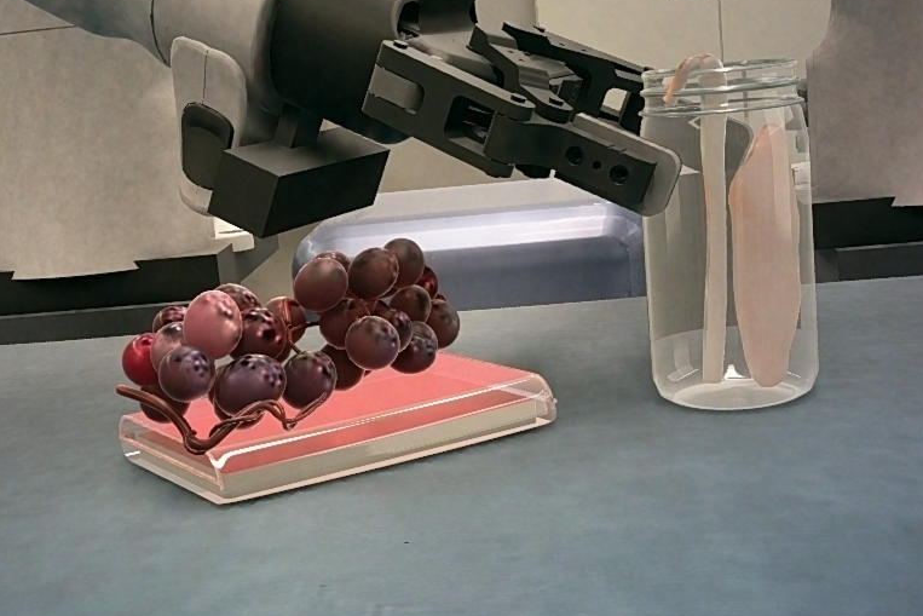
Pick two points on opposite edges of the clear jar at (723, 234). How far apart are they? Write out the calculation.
True size: about 5.6 cm
Opposite edges: (643, 238), (812, 231)
Apparent size = sqrt((812 - 643)^2 + (238 - 231)^2) = 169 px
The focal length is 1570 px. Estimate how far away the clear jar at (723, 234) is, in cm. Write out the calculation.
Distance = focal length * true size / apparent size = 1570 * 5.6 / 169 = 52.0 cm
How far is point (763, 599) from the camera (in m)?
0.36
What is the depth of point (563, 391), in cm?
58.8
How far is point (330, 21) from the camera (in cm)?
55.7
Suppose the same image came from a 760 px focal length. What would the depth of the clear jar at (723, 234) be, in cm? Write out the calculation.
Distance = focal length * true size / apparent size = 760 * 5.6 / 169 = 25.2 cm
